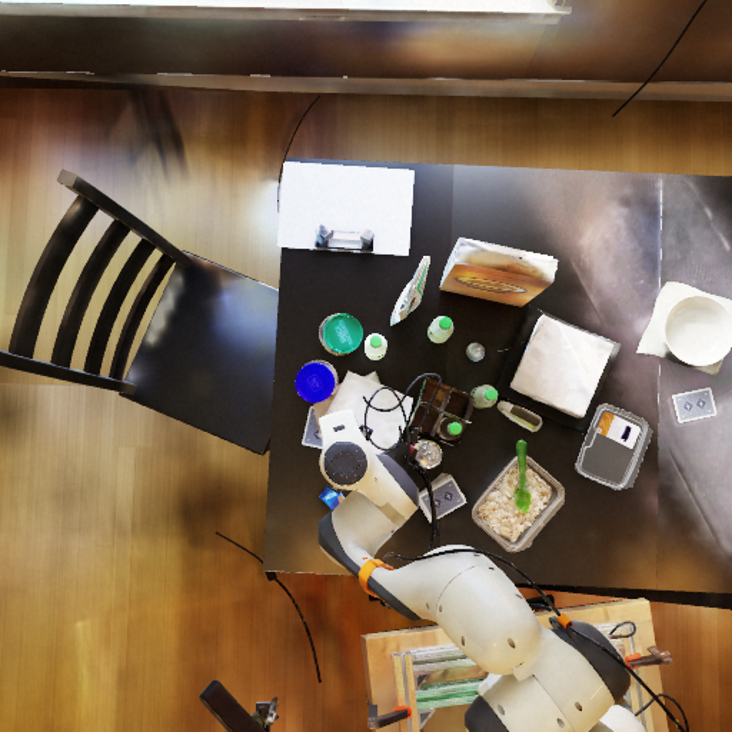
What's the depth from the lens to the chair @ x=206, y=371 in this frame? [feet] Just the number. 6.2
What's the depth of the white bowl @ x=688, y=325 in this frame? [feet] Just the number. 5.3
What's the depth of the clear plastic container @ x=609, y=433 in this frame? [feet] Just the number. 5.3
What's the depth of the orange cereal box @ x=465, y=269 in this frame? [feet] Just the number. 4.6
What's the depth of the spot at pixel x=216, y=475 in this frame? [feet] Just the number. 7.7
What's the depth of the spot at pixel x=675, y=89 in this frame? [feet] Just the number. 7.7
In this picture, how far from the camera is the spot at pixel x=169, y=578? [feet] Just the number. 7.6
